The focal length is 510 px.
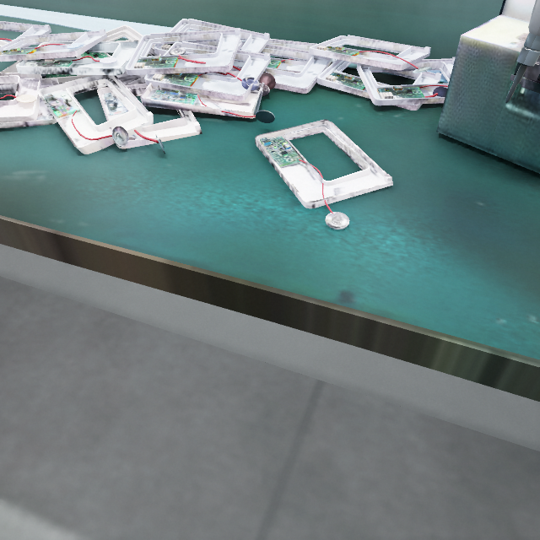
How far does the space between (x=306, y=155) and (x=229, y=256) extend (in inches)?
4.69

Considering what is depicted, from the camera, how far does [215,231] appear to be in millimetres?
316

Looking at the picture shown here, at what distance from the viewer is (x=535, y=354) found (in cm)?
24.6

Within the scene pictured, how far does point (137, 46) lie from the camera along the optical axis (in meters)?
0.464

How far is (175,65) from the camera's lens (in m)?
0.438

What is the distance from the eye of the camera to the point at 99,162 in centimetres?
37.3

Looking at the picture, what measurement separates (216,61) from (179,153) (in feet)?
0.369

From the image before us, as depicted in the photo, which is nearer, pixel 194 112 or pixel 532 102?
pixel 532 102

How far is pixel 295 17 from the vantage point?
59.5 cm

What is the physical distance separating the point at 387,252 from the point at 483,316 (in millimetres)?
65

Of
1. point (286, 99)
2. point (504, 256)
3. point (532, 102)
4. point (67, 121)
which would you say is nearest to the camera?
point (504, 256)

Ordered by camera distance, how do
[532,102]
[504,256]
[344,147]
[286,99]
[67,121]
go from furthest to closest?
1. [286,99]
2. [67,121]
3. [344,147]
4. [532,102]
5. [504,256]

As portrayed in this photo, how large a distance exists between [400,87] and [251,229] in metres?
0.207

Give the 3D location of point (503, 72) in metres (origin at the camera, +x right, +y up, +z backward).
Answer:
(0.153, 0.130, -0.333)

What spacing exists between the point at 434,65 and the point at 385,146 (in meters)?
0.134

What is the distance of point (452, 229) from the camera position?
1.027 feet

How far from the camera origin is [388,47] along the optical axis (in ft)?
1.581

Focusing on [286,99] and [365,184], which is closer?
[365,184]

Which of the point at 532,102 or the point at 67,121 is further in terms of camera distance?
the point at 67,121

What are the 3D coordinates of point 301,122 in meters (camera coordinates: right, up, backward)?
(0.026, 0.119, -0.410)

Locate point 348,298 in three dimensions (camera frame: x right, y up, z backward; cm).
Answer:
(4.2, -1.5, -27.4)

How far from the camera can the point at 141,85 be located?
0.452 meters
